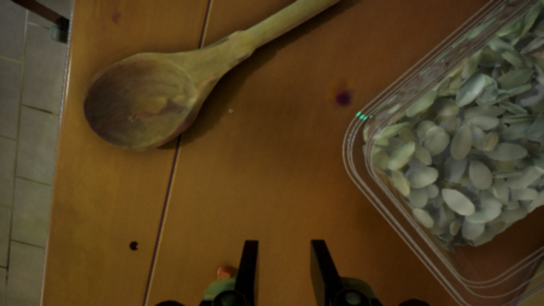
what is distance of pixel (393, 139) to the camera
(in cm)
15.9

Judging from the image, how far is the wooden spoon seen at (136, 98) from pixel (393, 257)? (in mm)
229

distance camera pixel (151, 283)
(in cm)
21.4

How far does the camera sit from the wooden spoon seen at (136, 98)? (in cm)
17.0

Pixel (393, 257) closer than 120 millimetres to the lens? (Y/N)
N

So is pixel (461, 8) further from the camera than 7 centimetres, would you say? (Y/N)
Y

